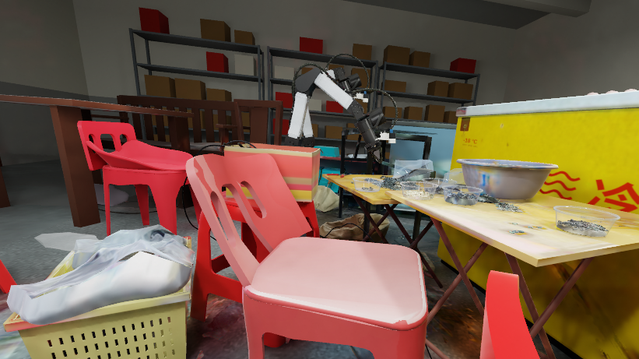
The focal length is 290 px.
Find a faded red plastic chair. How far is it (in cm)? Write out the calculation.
Location: (293, 295)
Edges: (246, 334), (426, 293)
Apparent size = sqrt((426 - 246)^2 + (334 - 293)^2) = 185 px
True size: about 39.5 cm
Distance = focal length * true size / apparent size = 290 * 39.5 / 185 = 61.9 cm
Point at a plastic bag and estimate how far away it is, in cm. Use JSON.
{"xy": [92, 287], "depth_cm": 67.2}
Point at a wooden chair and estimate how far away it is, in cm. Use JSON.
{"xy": [261, 109], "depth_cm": 263.1}
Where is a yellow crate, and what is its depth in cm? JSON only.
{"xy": [126, 333], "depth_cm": 78.2}
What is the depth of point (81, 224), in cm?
186.8
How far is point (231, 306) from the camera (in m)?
1.190
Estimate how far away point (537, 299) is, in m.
1.141
